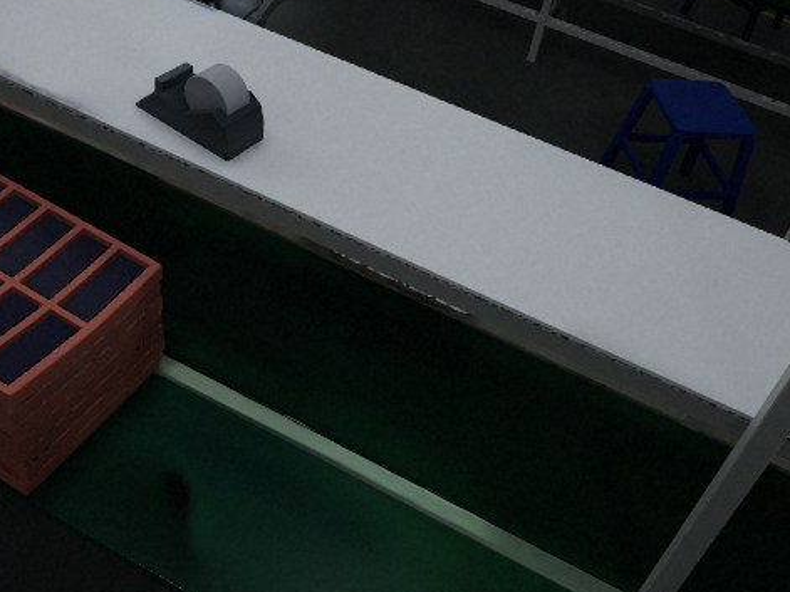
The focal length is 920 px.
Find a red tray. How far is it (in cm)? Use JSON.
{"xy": [19, 260], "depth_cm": 144.3}
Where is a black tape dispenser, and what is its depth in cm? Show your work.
Location: (195, 104)
Edges: (162, 73), (263, 135)
Apparent size = sqrt((263 - 162)^2 + (135 - 73)^2) = 119 px
True size ≈ 17.4 cm
Distance from the camera = focal length * true size / apparent size = 920 * 17.4 / 119 = 134.5 cm
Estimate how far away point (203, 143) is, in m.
1.352
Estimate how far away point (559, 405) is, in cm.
170.4
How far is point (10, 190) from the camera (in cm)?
154.0
